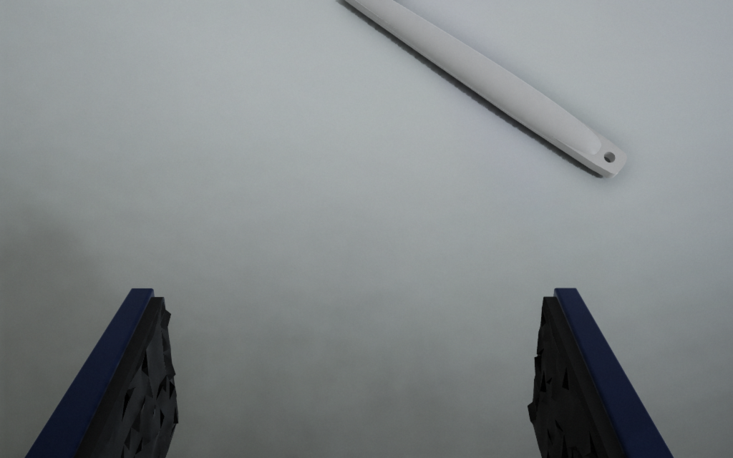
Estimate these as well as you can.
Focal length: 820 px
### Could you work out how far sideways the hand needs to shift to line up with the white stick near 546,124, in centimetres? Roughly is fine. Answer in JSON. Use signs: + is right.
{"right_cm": 6}

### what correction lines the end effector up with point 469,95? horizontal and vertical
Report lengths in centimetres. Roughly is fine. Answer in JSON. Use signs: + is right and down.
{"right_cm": 4, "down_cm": 0}

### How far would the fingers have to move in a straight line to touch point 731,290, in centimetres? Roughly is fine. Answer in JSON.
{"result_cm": 17}

